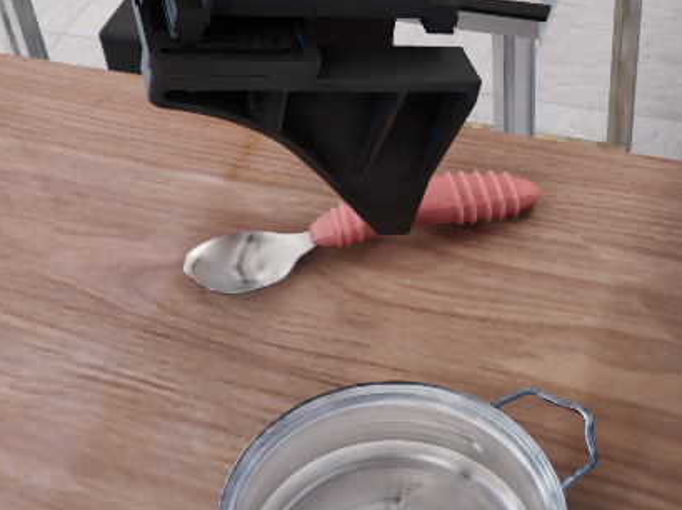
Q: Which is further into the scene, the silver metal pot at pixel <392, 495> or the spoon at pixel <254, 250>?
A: spoon
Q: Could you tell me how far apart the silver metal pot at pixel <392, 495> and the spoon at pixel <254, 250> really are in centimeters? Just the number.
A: 12.2
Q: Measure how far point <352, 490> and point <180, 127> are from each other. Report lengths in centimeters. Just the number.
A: 20.2
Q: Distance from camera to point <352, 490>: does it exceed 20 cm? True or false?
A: true
